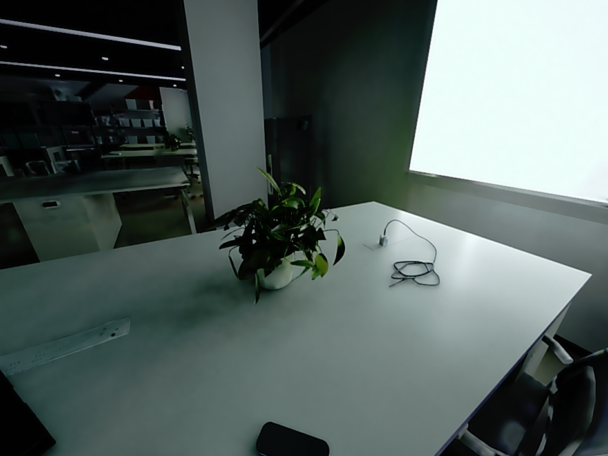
### What's the range from the camera to the small dark rounded block seen at 270,439? (in centimeters) Just the number.
41.4

### Can you tell how much farther the camera is from the thin coiled cable seen at 410,276 than from the green plant seen at 268,255? (in centimeters) Just the number.
21.3

### Is the gap between the camera and the surface at 206,319 smaller than 160 cm? (Y/N)
Y

### Distance, the thin coiled cable seen at 410,276 to the small dark rounded block seen at 270,439? (in centimeters) Just the number.
65.8

### Between the surface at 303,332 and the surface at 226,446, which is at greater depth?
surface at 303,332

### Does the surface at 543,259 or the surface at 216,411 sit farther from the camera?
surface at 543,259

### Can you tell if the surface at 328,328 is closer to the camera than the surface at 367,294? (Y/N)
Y

